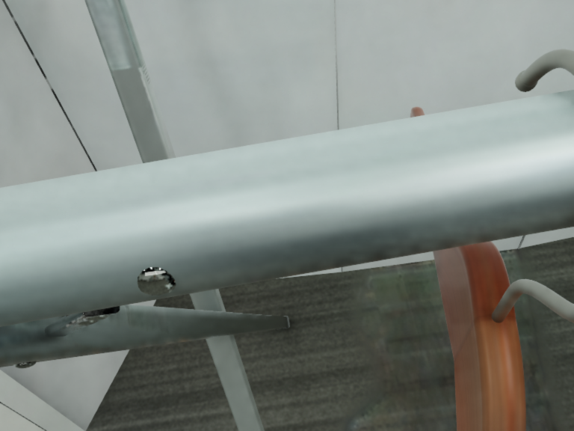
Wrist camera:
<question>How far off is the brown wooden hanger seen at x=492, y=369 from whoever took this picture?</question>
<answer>Roughly 6.9 inches from the viewpoint.</answer>
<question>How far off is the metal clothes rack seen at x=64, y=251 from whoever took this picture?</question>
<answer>Roughly 4.2 inches from the viewpoint.</answer>
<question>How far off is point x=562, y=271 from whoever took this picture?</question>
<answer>Roughly 56.6 inches from the viewpoint.</answer>
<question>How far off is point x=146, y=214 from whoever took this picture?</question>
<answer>Roughly 4.2 inches from the viewpoint.</answer>
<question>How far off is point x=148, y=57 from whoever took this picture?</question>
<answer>Roughly 36.5 inches from the viewpoint.</answer>
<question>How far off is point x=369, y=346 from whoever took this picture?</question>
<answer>Roughly 54.5 inches from the viewpoint.</answer>
